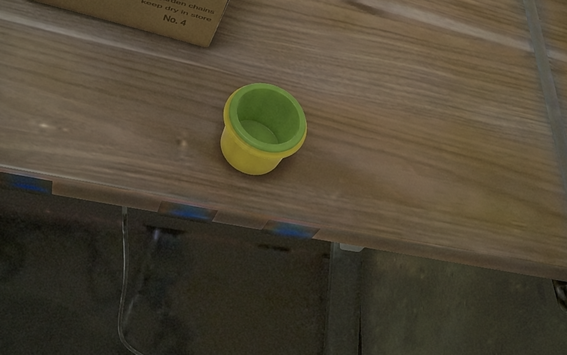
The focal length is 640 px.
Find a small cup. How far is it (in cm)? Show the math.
Location: (262, 104)
Opposite edges: (231, 99), (303, 135)
Span in pixels = √((303 - 231)² + (135 - 99)²) = 80 px
Actual span ≈ 5.0 cm
Depth = focal length · actual span / span in pixels = 640 · 5.0 / 80 = 40.0 cm
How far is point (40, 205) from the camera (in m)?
1.260
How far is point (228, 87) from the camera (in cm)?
45.2
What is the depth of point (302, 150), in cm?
44.7
